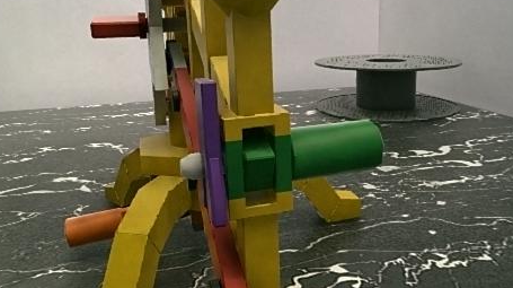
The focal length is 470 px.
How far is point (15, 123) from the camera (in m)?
0.609
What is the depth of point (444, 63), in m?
0.605
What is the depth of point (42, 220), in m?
0.316
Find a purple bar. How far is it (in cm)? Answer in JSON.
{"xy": [204, 101], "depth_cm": 11.9}
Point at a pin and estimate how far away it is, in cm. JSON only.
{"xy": [350, 148], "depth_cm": 13.2}
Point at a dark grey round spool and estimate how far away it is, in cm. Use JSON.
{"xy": [376, 72], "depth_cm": 62.8}
